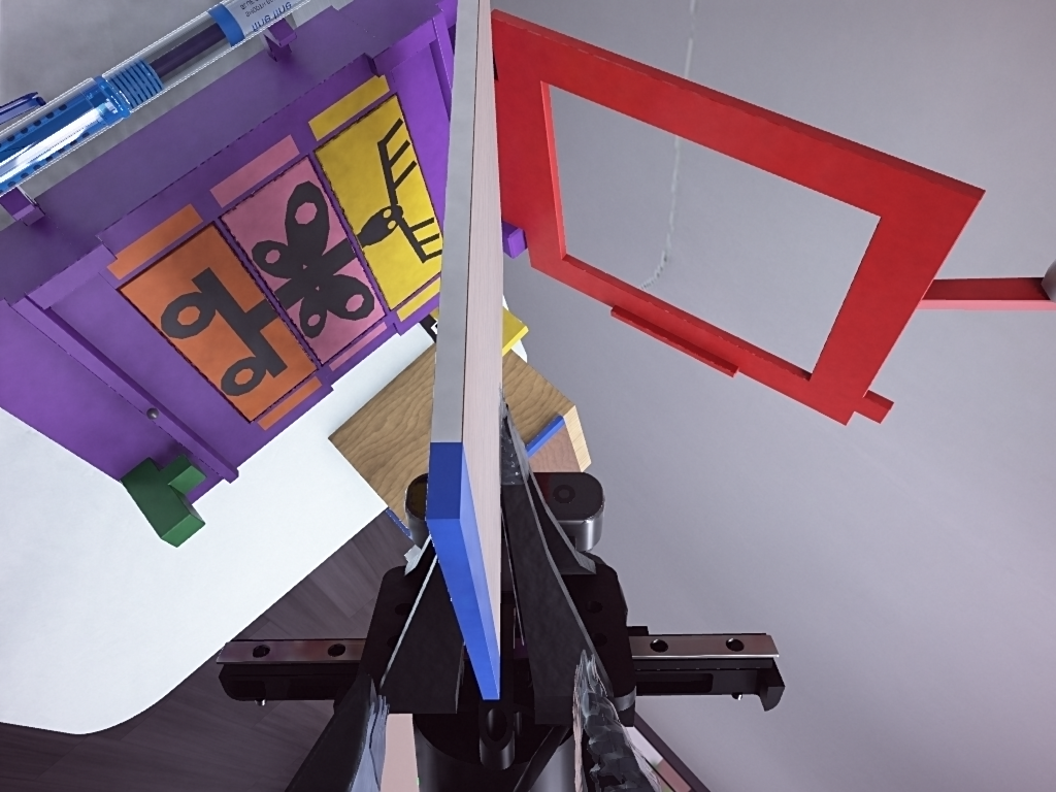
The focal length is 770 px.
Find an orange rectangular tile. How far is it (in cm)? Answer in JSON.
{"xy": [235, 345], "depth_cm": 28.0}
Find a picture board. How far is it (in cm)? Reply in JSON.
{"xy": [465, 278], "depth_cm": 10.6}
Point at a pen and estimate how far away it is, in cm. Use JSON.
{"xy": [226, 21], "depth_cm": 21.0}
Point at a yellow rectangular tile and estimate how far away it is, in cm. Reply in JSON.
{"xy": [383, 178], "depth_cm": 27.8}
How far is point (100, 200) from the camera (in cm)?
22.2
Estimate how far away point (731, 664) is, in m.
0.239
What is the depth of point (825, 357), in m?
0.277
